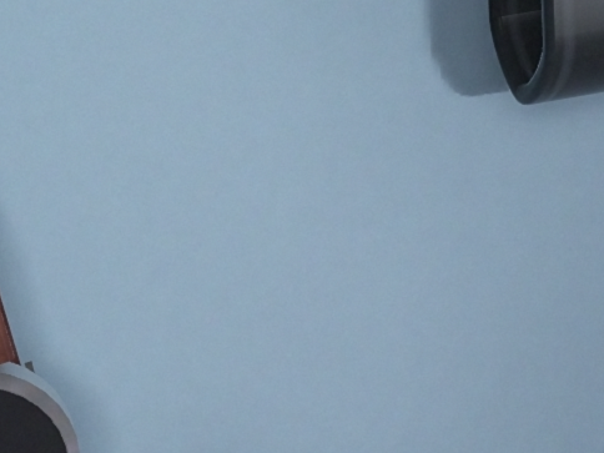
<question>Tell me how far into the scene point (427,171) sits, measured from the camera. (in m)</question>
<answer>Approximately 0.217 m.</answer>
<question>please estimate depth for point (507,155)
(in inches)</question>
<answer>Approximately 8.6 in.</answer>
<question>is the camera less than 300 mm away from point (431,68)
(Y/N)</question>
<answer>Y.</answer>
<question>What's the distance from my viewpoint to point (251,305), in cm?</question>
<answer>Approximately 21.7 cm.</answer>
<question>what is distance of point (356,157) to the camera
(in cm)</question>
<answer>Approximately 21.4 cm.</answer>
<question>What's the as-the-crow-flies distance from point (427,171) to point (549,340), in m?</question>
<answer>Approximately 0.034 m.</answer>
